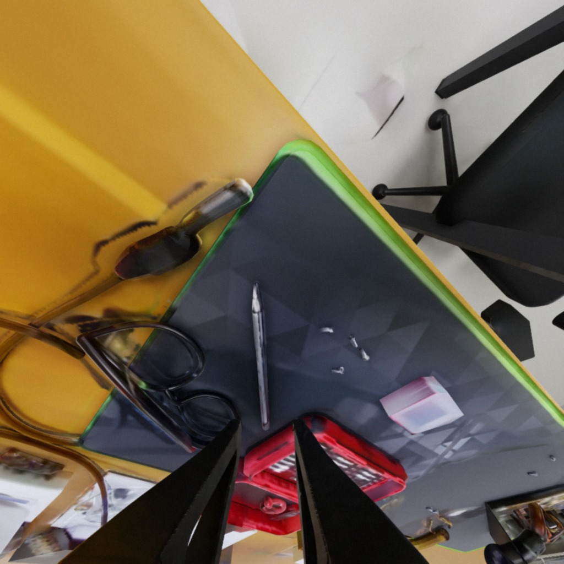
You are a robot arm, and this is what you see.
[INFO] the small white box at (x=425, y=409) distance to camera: 168 millimeters
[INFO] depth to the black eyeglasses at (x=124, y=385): 127 millimeters
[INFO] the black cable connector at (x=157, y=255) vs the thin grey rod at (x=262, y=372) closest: the black cable connector
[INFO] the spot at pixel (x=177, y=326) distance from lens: 136 millimeters
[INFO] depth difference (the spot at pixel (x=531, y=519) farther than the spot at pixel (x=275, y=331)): 144 millimeters
